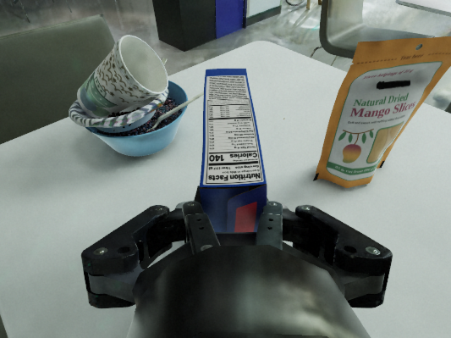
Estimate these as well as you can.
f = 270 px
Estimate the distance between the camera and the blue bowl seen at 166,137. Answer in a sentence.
Its depth is about 43.0 centimetres.
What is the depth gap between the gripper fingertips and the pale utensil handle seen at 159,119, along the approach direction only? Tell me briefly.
About 24.0 centimetres along the axis.
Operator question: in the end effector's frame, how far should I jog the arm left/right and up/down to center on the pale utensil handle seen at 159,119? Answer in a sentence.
Aligning the claw with the pale utensil handle seen at 159,119 in the gripper's own frame takes 10.8 centimetres left and 4.1 centimetres up.
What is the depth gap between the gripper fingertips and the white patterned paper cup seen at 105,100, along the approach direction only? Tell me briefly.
About 20.3 centimetres.
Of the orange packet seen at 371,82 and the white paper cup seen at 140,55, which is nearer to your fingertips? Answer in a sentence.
Go with the orange packet.
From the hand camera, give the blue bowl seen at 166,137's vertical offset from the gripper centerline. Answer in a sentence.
Nudge it 1.2 centimetres up.
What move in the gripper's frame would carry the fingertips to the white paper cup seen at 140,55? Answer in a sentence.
The gripper should go 13.3 centimetres left, 13.8 centimetres up and 24.3 centimetres forward.
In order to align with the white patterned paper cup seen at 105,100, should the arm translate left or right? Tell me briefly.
Left.
